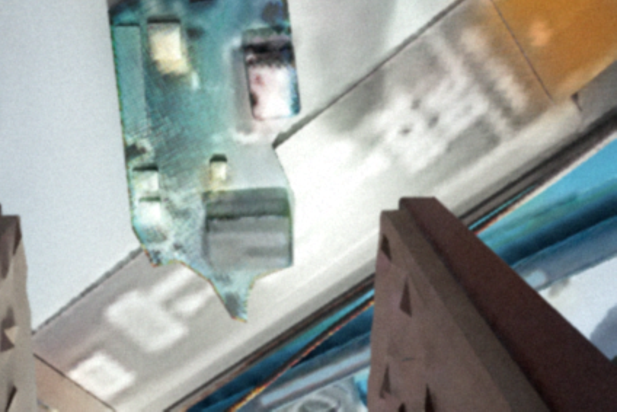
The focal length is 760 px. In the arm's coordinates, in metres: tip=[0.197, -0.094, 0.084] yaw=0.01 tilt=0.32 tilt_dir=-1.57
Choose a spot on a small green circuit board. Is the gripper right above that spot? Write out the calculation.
Small green circuit board: pixel (181, 67)
Where the gripper would land: (204, 195)
Gap right in the picture: about -0.003 m
Gap up in the picture: about 0.017 m
Picture right, in the arm's axes = (cos(yaw), sin(yaw)) = (cos(0.01), sin(0.01)) = (1.000, 0.010)
Picture up, in the arm's axes = (-sin(yaw), cos(yaw)) = (-0.010, 1.000)
Move = gap right * picture right + gap up * picture up = -0.003 * (1.000, 0.010) + 0.017 * (-0.010, 1.000) = (-0.003, 0.017) m
New position = tip + move = (0.197, -0.094) + (-0.003, 0.017) = (0.194, -0.077) m
Distance to move = sqrt((-0.003)^2 + 0.017^2) = 0.017 m
Lined up (within 0.02 m)? 0.017 < 0.02, so yes
